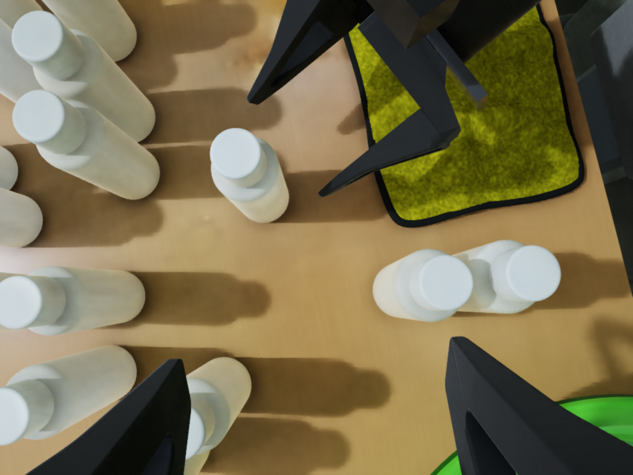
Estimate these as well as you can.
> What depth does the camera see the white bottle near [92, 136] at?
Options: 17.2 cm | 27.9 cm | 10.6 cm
27.9 cm
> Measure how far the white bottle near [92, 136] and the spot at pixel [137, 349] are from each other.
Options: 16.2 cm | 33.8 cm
16.2 cm
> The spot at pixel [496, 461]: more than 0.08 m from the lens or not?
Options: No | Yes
Yes
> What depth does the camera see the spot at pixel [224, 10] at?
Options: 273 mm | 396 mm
396 mm
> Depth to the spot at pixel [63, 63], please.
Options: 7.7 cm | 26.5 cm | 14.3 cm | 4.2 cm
26.5 cm
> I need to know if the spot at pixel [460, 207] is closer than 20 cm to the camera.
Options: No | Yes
No
